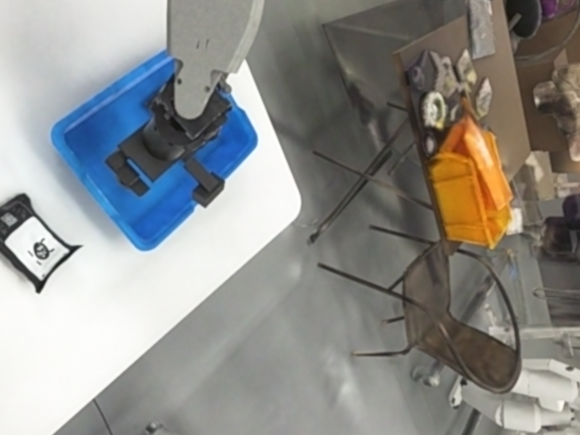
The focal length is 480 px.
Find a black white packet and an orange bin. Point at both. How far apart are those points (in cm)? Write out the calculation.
Black white packet: at (24, 254), depth ≈ 67.0 cm
Orange bin: at (463, 174), depth ≈ 147.8 cm
Gap across the image ≈ 93.0 cm
Depth gap = 147.8 - 67.0 = 80.8 cm
Distance = √(gap across the image² + depth gap²) = √(93.0² + 80.8²) = 123.2 cm
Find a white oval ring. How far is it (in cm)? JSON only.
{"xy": [426, 108], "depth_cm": 150.9}
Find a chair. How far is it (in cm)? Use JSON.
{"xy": [480, 357], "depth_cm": 214.4}
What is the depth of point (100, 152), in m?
0.782
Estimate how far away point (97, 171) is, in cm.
77.8
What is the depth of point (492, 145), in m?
1.557
